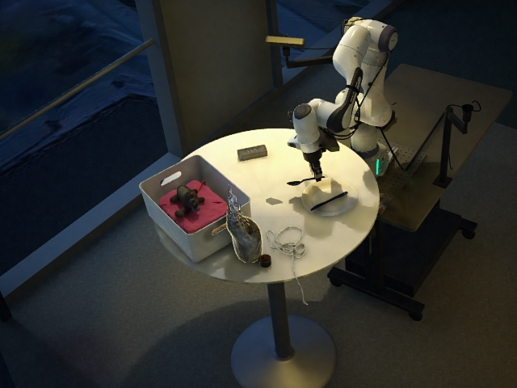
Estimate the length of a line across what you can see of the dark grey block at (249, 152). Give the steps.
True size ≈ 13.1 cm
Endpoints: (237, 155), (267, 149)
Apparent size = √((267 − 237)² + (155 − 149)²) = 31 px
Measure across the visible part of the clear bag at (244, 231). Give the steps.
True size ≈ 30.2 cm
Endpoints: (228, 184), (255, 261)
Apparent size = √((255 − 228)² + (261 − 184)²) = 82 px
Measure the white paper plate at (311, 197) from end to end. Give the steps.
True size ≈ 22.6 cm
Endpoints: (301, 196), (358, 196)
Apparent size = 358 − 301 = 57 px
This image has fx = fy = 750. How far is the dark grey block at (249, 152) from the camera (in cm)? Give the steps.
Depth = focal length × true size ÷ apparent size = 750 × 13.1 ÷ 31 = 316.9 cm
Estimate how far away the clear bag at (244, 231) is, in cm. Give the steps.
Depth = focal length × true size ÷ apparent size = 750 × 30.2 ÷ 82 = 276.2 cm
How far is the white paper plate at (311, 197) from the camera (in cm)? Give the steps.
Depth = focal length × true size ÷ apparent size = 750 × 22.6 ÷ 57 = 297.4 cm
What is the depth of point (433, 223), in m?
4.092
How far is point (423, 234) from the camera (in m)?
4.036
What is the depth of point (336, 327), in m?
3.878
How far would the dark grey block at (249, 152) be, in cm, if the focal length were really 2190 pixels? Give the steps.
Depth = focal length × true size ÷ apparent size = 2190 × 13.1 ÷ 31 = 925.5 cm
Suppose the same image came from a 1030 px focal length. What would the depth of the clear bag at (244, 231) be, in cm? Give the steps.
Depth = focal length × true size ÷ apparent size = 1030 × 30.2 ÷ 82 = 379.3 cm
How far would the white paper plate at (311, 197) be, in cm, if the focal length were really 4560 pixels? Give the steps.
Depth = focal length × true size ÷ apparent size = 4560 × 22.6 ÷ 57 = 1808.0 cm
